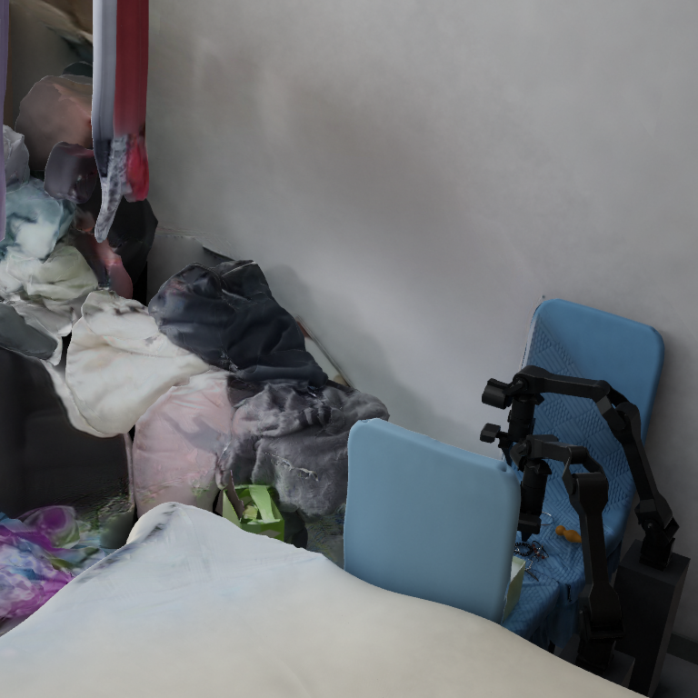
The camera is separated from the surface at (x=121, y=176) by 292 centimeters.
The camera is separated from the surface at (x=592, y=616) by 242 centimeters.
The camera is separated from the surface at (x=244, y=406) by 312 centimeters.
